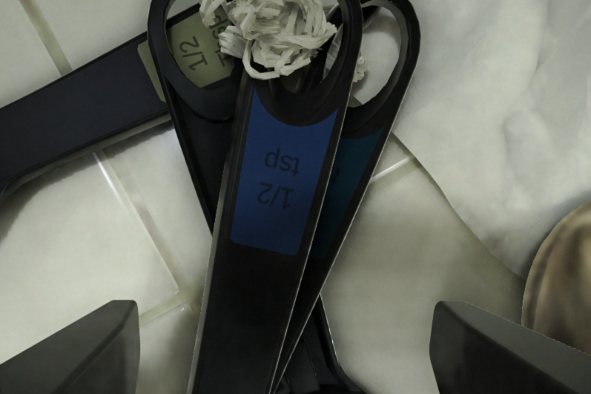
How far is it from the fingertips to the surface at x=477, y=134? Use cm. Answer: Roughly 6.8 cm.
does the surface at x=483, y=43 fall within 4 cm of gripper tips Answer: No
